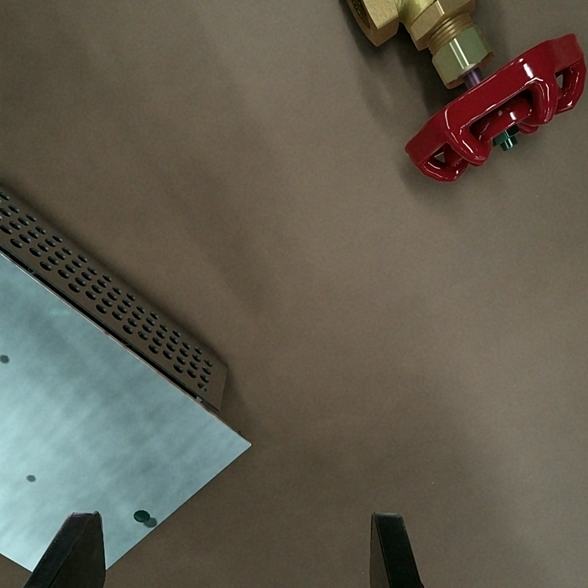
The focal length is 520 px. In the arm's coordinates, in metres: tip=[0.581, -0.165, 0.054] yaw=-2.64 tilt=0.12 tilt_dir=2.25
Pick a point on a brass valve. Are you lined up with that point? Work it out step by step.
Brass valve: at (482, 107)
Where the gripper would land: (258, 377)
Error right in the image ≈ 0.061 m
Error up in the image ≈ 0.105 m
Image right, in the arm's axes = (cos(yaw), sin(yaw)) = (cos(-2.64), sin(-2.64)) = (-0.877, -0.481)
Image up, in the arm's axes = (-sin(yaw), cos(yaw)) = (0.481, -0.877)
Move = error right * image right + error up * image up = 0.061 * (-0.877, -0.481) + 0.105 * (0.481, -0.877) = (-0.003, -0.121) m
Goal = tip + move = (0.581, -0.165) + (-0.003, -0.121) = (0.578, -0.286) m
Distance to move = sqrt((-0.003)^2 + (-0.121)^2) = 0.121 m
Lined up (within 0.02 m)? 0.121 >= 0.02, so no
